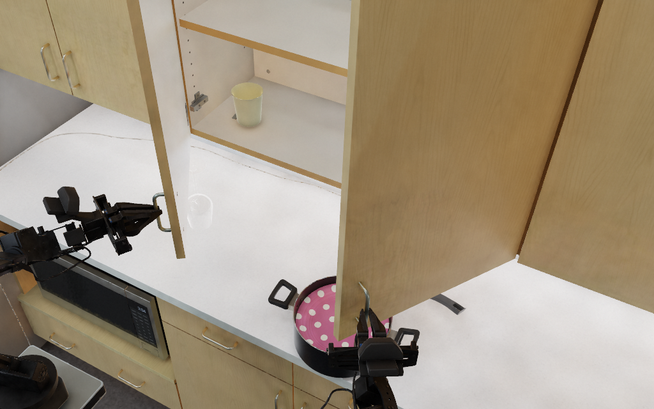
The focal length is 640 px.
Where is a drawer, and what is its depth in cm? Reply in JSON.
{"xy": [58, 338], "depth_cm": 240.4}
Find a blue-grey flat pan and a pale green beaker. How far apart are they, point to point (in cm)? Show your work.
Blue-grey flat pan: at (451, 305), depth: about 162.3 cm
Pale green beaker: at (248, 97), depth: about 170.8 cm
Offset in the image plane: about 75.0 cm
Depth offset = 170.8 - 162.3 = 8.5 cm
Total distance = sqrt(offset in the image plane^2 + depth offset^2) = sqrt(75.0^2 + 8.5^2) = 75.5 cm
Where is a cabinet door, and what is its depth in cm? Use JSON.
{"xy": [169, 127], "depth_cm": 125.3}
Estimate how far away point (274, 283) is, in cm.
175.6
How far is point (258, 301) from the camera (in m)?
1.709
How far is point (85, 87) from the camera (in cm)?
176.9
